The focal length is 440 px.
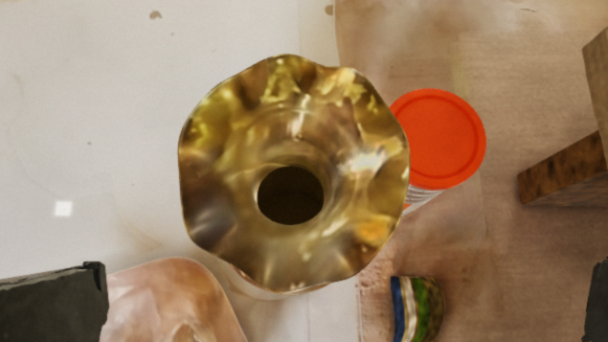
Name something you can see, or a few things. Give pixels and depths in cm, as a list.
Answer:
- brass vase (258, 192): 39.8 cm

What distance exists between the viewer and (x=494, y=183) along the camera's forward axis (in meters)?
0.54

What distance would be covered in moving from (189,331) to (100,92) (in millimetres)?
344

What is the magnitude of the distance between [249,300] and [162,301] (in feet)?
0.38

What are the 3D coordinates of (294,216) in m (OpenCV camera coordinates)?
(-0.009, 0.042, 0.405)

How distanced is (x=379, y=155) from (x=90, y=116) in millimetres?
467

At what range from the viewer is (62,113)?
558mm

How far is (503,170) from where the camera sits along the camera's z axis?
0.55 m

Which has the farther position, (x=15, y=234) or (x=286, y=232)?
(x=15, y=234)

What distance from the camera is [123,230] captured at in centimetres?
51.9

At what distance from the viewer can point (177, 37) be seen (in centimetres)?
59.3

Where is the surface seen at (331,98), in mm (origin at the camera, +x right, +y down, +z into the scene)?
(14, -37, 223)

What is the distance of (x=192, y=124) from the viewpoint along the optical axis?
0.21 metres

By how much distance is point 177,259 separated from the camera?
1.552ft

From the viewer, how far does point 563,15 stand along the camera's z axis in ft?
2.02

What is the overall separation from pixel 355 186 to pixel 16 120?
51.7 centimetres

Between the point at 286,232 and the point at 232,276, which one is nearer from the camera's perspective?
the point at 286,232

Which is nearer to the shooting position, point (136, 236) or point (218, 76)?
point (136, 236)
